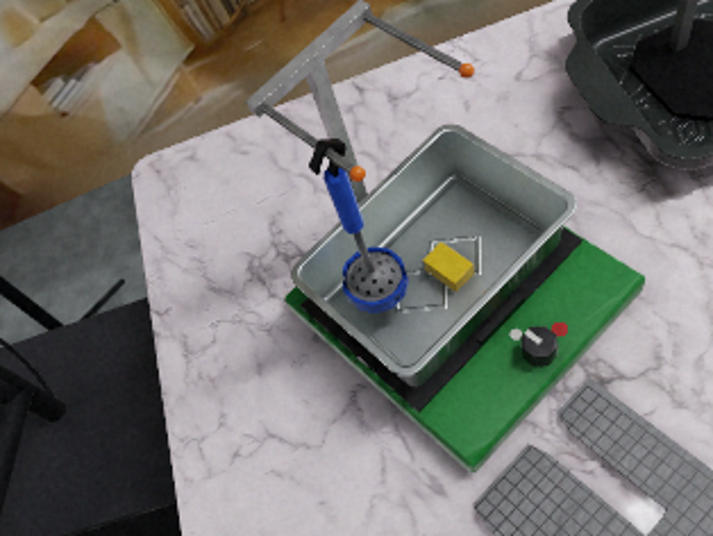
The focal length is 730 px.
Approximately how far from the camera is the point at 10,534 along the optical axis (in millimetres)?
842

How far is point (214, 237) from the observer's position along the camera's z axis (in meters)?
0.852

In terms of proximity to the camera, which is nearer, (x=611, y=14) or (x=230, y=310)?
(x=230, y=310)

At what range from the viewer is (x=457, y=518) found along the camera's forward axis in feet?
2.139

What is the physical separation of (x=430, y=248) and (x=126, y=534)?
1044 millimetres

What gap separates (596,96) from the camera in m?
0.768

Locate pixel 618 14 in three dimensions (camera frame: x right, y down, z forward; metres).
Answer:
(0.300, -0.291, 0.857)

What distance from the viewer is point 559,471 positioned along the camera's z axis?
64.6 centimetres

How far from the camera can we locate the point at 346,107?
906 mm

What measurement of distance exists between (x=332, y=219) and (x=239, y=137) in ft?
0.615

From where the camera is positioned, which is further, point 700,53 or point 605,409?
point 700,53

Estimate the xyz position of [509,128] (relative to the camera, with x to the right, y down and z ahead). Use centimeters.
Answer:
(17.3, -15.9, 84.1)

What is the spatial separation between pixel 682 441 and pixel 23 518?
0.722 m

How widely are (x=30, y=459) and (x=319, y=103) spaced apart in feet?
1.969

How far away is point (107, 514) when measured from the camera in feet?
2.725

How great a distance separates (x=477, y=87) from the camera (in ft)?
2.884

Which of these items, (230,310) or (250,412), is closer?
(250,412)
